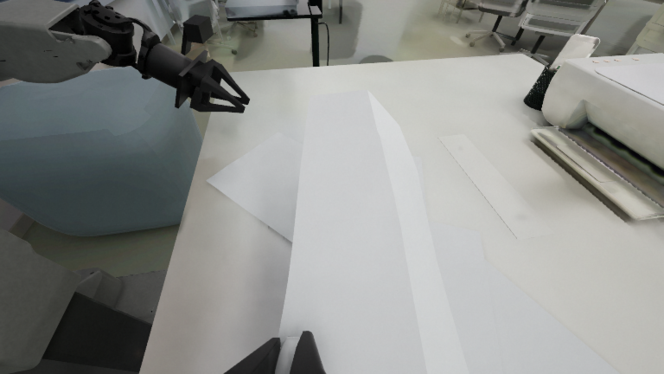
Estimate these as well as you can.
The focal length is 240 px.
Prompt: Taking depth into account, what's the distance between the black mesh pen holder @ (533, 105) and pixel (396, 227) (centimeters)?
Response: roughly 83.8 cm

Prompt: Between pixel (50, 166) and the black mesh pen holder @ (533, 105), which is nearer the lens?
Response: the black mesh pen holder @ (533, 105)

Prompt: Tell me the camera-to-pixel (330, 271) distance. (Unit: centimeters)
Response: I'd estimate 10.6 cm.

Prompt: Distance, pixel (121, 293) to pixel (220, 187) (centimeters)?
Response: About 70.9 cm.

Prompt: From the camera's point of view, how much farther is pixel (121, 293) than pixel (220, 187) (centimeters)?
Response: 34.3 cm farther.

